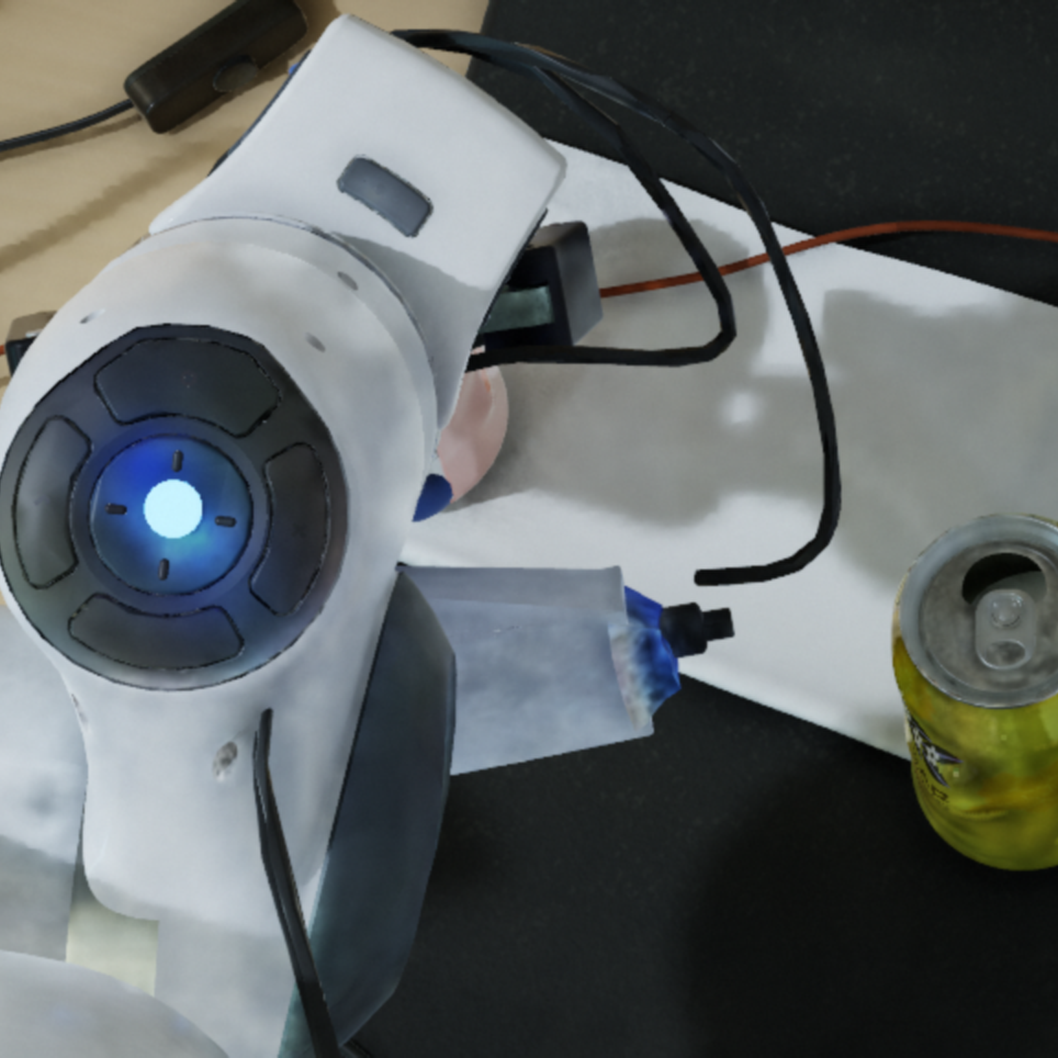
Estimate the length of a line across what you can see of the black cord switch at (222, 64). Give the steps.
Actual size ≈ 2.3 cm
Edges: (197, 27), (238, 88)
Size in the image = √((238 − 197)² + (88 − 27)²) = 73 px
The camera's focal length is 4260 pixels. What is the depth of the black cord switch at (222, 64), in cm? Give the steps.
Depth = focal length × actual size ÷ size in the image = 4260 × 2.3 ÷ 73 = 134.2 cm
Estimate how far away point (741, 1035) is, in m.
1.194
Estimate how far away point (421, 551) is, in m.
1.246
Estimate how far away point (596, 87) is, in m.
0.964
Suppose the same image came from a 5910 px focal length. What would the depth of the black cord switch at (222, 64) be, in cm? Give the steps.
Depth = focal length × actual size ÷ size in the image = 5910 × 2.3 ÷ 73 = 186.2 cm
